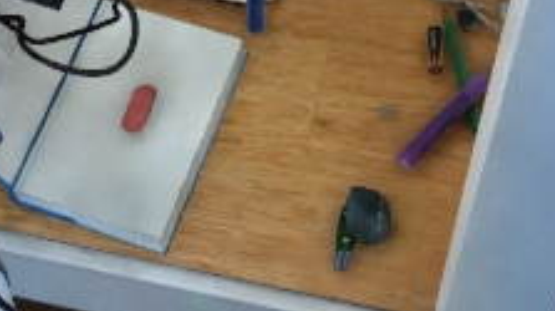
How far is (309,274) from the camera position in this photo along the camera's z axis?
1340 mm

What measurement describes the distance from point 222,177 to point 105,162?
0.377 feet

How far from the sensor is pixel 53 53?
1383 millimetres

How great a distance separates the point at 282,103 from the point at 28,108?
0.825ft

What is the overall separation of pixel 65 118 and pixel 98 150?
0.160 ft

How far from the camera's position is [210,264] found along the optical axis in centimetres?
134.5

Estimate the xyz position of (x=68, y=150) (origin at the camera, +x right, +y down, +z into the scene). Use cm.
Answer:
(-20.1, -0.5, 136.5)

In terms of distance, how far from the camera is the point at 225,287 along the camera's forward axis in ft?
4.399

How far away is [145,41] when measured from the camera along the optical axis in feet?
4.652

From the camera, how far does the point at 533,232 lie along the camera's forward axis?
32.07 inches

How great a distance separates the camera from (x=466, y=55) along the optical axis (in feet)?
4.733

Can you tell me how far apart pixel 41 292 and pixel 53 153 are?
6.63 inches

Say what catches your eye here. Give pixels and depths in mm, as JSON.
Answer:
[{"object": "green correction tape", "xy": [359, 210], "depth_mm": 1344}]

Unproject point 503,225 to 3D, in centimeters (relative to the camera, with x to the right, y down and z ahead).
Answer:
(12.9, 4.0, 83.3)

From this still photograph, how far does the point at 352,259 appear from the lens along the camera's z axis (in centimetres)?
134.7
